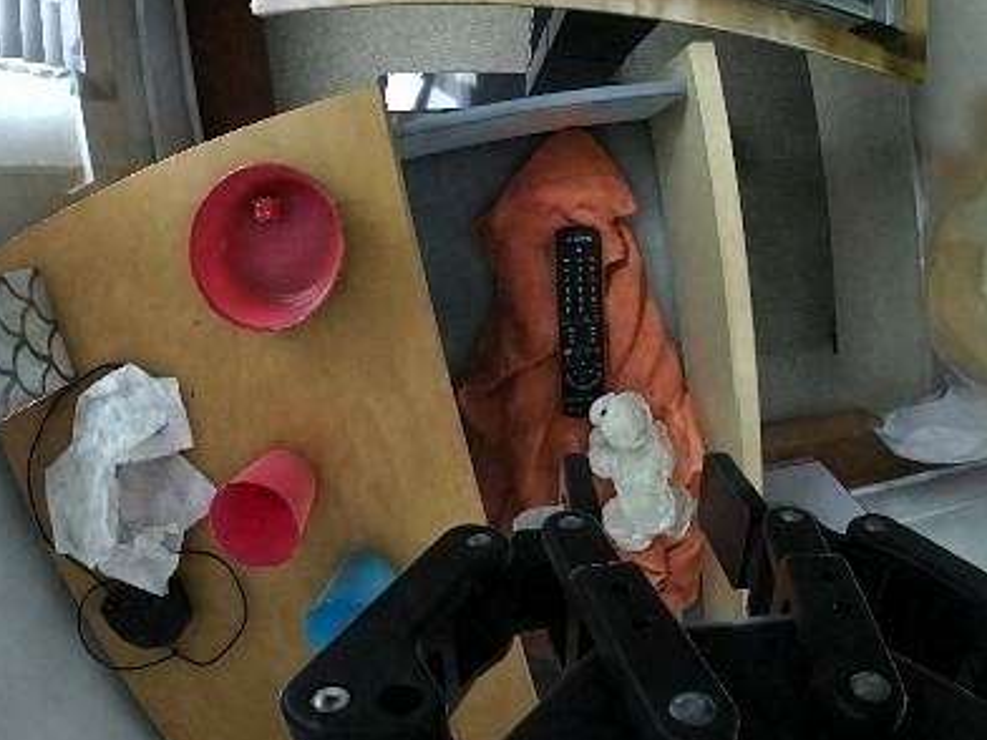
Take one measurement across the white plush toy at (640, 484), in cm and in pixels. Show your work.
Real size ≈ 16.0 cm
Opposite edges: (616, 395), (654, 536)
Apparent size = √((654 - 616)² + (536 - 395)²) = 146 px
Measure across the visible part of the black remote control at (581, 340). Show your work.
Real size ≈ 21.5 cm
Opposite edges: (577, 224), (584, 417)
Apparent size = √((584 - 577)² + (417 - 224)²) = 193 px
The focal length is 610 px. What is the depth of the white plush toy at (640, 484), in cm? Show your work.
Depth = focal length · real size / apparent size = 610 · 16.0 / 146 = 66.8 cm
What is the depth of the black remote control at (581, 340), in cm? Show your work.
Depth = focal length · real size / apparent size = 610 · 21.5 / 193 = 68.0 cm
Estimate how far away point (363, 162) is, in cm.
40.2
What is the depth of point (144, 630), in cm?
49.3
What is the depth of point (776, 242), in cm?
115.8
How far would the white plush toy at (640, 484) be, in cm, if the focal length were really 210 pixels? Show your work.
Depth = focal length · real size / apparent size = 210 · 16.0 / 146 = 23.0 cm
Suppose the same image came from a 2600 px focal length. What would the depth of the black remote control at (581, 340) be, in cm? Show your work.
Depth = focal length · real size / apparent size = 2600 · 21.5 / 193 = 289.6 cm
